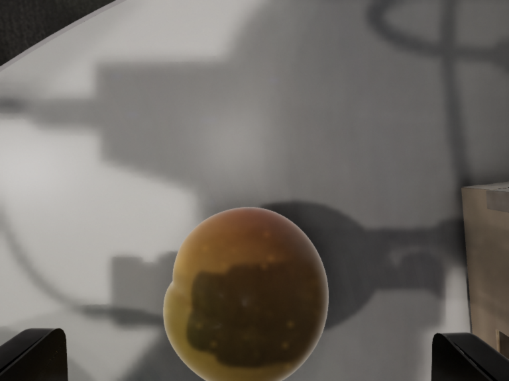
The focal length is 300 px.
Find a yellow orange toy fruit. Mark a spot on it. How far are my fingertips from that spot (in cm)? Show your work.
Where the fingertips would meet: at (249, 347), depth ≈ 6.7 cm
Yellow orange toy fruit: at (240, 321), depth ≈ 8.2 cm
Forward = object depth − fingertip depth = 8.2 − 6.7 = 1.5 cm
Right of the fingertips ≈ -0.3 cm
Down from the fingertips ≈ 0.1 cm
Distance = √(forward² + right² + down²) = √(1.5² + (-0.3)² + 0.1²) = 1.5 cm
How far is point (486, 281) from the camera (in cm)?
12.4
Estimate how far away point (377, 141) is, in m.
0.13
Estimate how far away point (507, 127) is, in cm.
13.2
